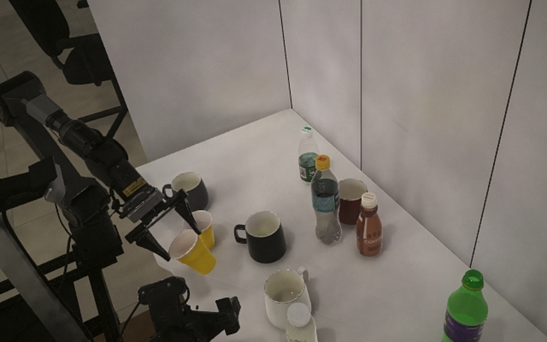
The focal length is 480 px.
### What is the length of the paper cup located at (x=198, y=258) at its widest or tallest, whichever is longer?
99 millimetres.

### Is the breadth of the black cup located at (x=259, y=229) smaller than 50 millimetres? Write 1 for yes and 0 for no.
0

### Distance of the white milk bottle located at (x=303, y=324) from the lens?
826 millimetres.

